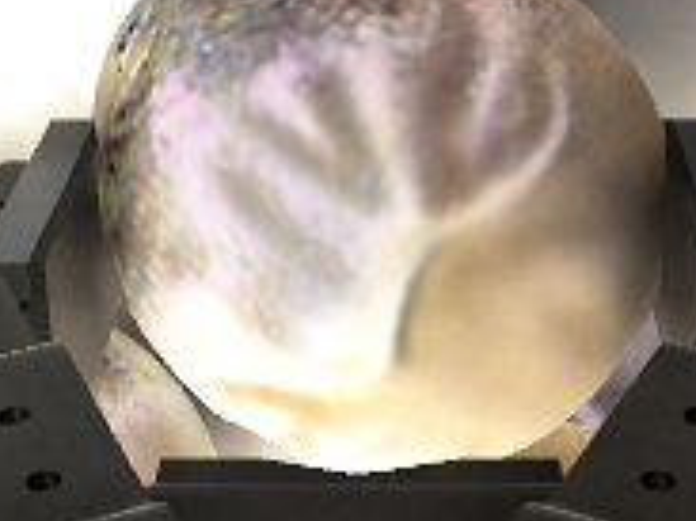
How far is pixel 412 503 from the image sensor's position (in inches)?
5.06

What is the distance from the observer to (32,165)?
0.182 meters

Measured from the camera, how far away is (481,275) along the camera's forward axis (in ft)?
0.548

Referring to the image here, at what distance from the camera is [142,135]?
0.175 m

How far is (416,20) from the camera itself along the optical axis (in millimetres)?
170

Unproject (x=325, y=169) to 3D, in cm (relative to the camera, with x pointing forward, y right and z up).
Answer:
(16.6, -0.2, 0.9)

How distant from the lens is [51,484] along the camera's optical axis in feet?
0.406

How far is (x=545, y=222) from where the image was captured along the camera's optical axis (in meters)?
0.168

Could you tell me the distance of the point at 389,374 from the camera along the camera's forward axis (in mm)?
168

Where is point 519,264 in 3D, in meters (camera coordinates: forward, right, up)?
(0.167, 0.017, 0.000)

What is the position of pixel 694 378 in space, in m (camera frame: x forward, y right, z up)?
(0.131, 0.026, -0.009)

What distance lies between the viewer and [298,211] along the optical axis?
0.166 m
